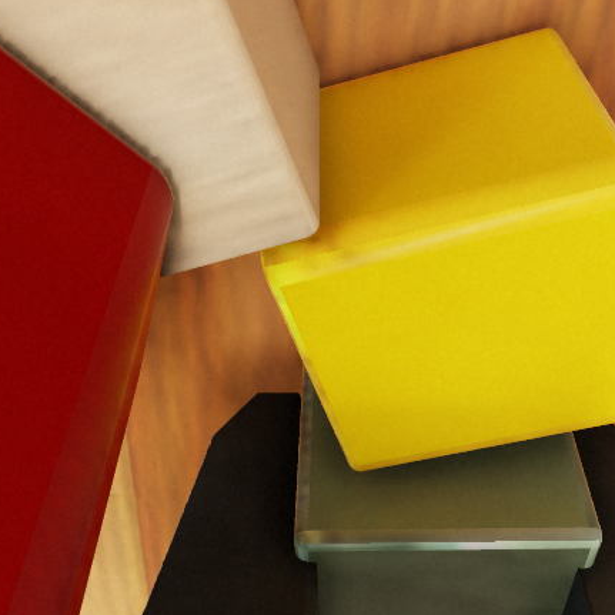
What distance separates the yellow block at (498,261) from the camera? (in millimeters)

About 59 mm

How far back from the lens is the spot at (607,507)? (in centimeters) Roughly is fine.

About 8 cm

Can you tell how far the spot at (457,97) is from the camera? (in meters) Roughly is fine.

About 0.07 m

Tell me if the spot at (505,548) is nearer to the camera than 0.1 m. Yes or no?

Yes

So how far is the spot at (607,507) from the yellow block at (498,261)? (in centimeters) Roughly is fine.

About 4 cm

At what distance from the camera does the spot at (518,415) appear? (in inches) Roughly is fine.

About 3 in

